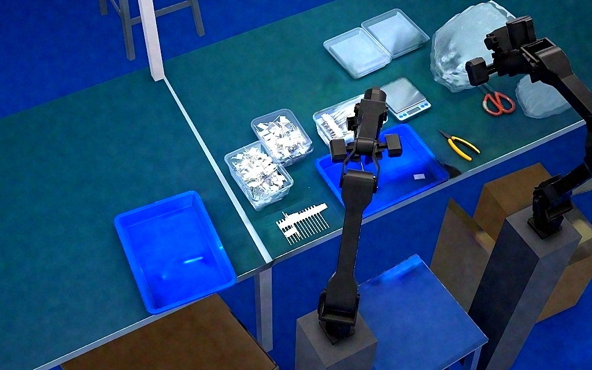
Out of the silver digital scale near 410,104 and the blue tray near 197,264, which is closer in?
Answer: the blue tray
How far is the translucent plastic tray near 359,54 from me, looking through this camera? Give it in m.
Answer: roughly 2.41 metres
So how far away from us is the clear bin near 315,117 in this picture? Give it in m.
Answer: roughly 2.21 metres
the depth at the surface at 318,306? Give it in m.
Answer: roughly 1.81 metres
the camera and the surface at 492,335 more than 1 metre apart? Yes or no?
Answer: yes
